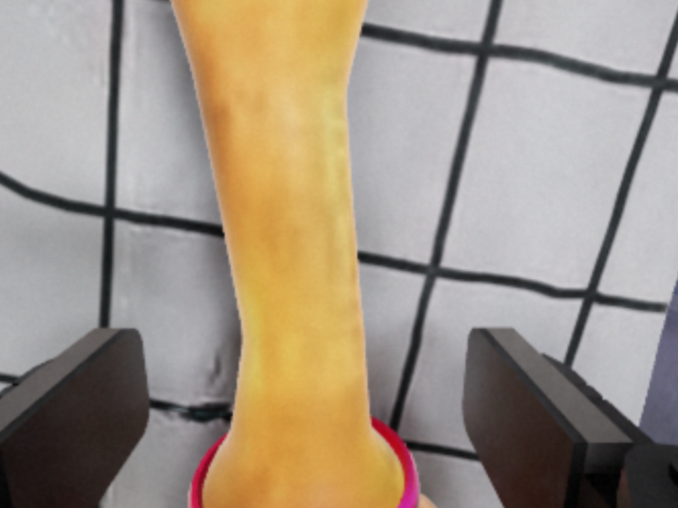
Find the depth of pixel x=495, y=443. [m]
0.073 metres
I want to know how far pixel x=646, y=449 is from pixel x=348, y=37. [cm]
6.9 centimetres
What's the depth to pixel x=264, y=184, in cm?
7.4 centimetres
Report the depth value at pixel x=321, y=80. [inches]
2.9 inches
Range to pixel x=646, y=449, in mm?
47 millimetres
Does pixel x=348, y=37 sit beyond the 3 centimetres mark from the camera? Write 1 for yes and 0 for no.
1
